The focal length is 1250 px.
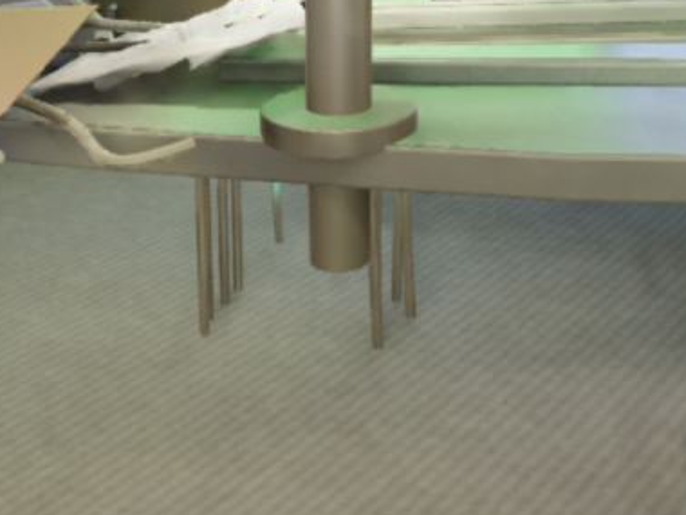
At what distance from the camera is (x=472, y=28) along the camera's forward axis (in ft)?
2.012

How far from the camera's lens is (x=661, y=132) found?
50.9cm

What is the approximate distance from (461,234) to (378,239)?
496mm

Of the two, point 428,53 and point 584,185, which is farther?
point 428,53

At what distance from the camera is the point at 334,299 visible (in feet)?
7.562

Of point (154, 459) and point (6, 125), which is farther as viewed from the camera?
point (154, 459)

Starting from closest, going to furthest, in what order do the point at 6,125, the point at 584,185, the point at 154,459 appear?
the point at 584,185 < the point at 6,125 < the point at 154,459

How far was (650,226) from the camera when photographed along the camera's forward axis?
2.567 m

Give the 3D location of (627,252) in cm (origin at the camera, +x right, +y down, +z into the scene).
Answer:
(54.9, -1.1, 245.6)

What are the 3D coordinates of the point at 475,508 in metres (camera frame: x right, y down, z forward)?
(0.176, 0.334, 1.701)

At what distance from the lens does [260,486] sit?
5.772 feet

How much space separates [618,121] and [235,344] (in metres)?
1.666

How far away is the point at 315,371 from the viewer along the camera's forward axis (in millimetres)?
2058

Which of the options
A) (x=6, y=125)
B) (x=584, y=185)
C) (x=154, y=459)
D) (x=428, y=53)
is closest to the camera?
(x=584, y=185)

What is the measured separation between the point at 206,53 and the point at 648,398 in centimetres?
151.4

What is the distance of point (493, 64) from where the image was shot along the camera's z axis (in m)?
0.582

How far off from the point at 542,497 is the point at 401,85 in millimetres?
1217

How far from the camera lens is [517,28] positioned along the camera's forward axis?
611 mm

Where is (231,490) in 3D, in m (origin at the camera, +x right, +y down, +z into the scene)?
(-0.155, 0.324, 1.753)

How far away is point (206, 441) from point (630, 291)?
34.00 inches

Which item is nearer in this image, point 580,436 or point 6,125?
point 6,125

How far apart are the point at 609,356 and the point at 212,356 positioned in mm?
655

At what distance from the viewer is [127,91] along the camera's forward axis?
23.90 inches
